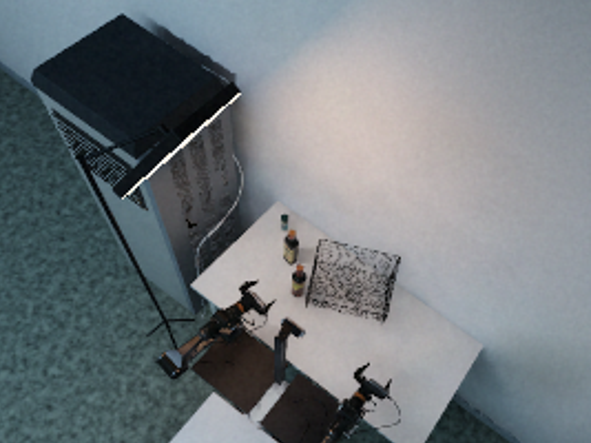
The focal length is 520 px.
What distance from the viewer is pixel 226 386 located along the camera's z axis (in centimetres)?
204.5

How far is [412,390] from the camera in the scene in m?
2.089

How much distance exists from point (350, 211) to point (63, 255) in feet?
6.245

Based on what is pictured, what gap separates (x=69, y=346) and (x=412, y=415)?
1924 millimetres

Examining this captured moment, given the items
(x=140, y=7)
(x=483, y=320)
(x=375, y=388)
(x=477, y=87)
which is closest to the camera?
(x=477, y=87)

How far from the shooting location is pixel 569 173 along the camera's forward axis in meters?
1.334

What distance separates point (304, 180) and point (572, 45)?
129.9 cm

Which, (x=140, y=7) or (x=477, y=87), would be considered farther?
(x=140, y=7)

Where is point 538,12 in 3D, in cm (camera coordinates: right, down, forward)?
(54.1, -45.6, 113.4)

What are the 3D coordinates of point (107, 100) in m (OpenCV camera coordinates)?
(-0.623, -0.399, 1.890)

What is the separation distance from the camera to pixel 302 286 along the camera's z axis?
7.219 ft

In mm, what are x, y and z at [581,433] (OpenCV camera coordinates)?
(1314, 966, 2150)

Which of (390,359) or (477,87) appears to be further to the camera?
(390,359)

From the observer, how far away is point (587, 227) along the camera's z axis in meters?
1.404

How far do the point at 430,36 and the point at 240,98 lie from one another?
98.9 cm

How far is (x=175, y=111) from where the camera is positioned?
189.7cm

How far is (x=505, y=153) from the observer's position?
1.440 m

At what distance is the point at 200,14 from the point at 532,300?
157.8 centimetres

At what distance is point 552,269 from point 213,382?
4.401 ft

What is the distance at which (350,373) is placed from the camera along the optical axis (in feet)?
6.967

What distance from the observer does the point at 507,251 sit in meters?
1.695

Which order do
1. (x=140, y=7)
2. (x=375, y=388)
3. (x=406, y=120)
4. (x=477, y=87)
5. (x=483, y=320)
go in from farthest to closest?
1. (x=140, y=7)
2. (x=483, y=320)
3. (x=375, y=388)
4. (x=406, y=120)
5. (x=477, y=87)

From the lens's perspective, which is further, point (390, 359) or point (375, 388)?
point (390, 359)
